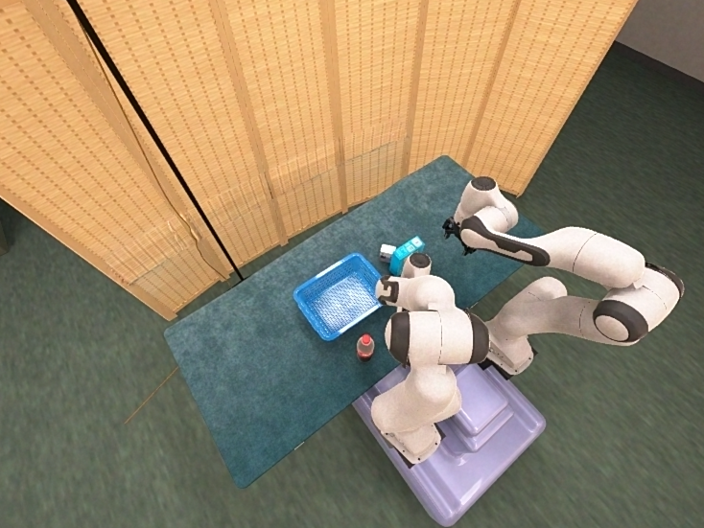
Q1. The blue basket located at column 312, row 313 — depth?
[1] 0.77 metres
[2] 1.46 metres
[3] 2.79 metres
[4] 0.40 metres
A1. 2

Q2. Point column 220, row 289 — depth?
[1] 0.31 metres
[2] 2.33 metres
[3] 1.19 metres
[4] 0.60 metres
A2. 2

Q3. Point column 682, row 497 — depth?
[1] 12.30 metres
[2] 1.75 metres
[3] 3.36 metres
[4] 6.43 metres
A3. 2

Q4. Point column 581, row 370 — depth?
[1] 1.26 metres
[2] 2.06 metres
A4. 2

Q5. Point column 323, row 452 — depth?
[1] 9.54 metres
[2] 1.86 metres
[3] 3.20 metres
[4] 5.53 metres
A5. 2

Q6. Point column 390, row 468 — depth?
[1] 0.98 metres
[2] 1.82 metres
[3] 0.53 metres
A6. 2

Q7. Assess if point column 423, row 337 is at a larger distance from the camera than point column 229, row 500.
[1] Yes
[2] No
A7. 2

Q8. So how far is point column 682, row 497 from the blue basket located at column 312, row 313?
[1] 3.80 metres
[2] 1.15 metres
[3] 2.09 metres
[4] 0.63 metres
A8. 3

